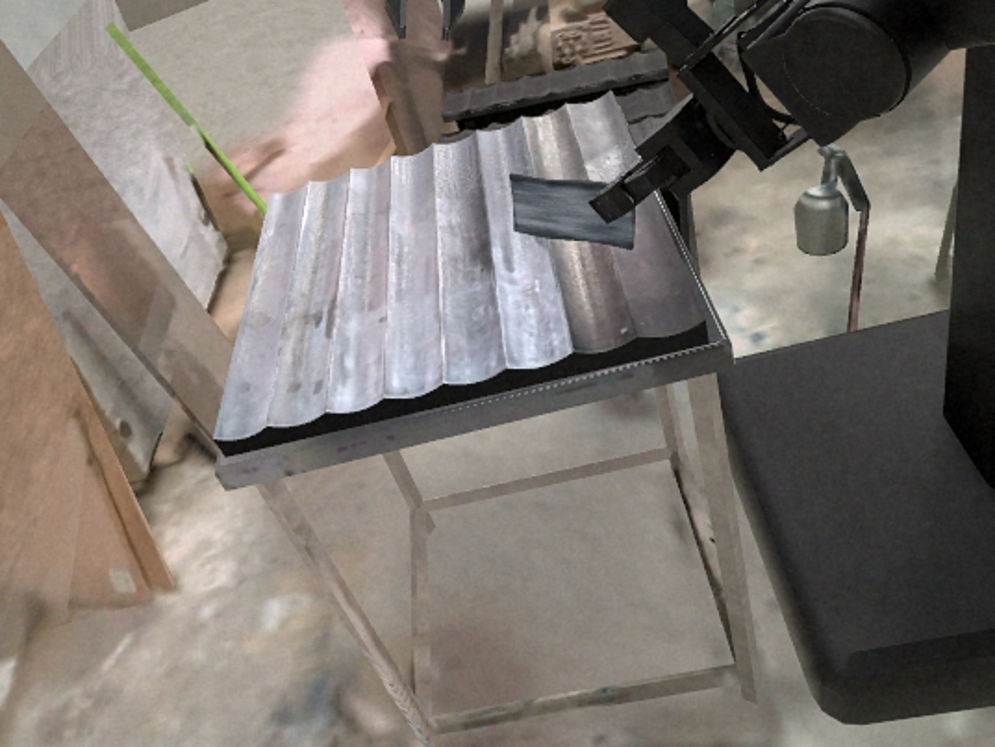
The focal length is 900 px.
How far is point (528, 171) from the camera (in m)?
1.096
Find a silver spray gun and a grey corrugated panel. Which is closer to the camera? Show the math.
Silver spray gun: at (823, 204), depth ≈ 183.9 cm
Grey corrugated panel: at (393, 310), depth ≈ 97.3 cm
Depths: 97.3 < 183.9
Closer to the camera: grey corrugated panel
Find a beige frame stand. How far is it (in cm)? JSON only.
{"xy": [710, 536], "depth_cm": 140.6}
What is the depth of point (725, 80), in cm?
67.8
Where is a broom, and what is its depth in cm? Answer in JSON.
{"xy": [230, 171], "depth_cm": 230.0}
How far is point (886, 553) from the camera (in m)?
1.133
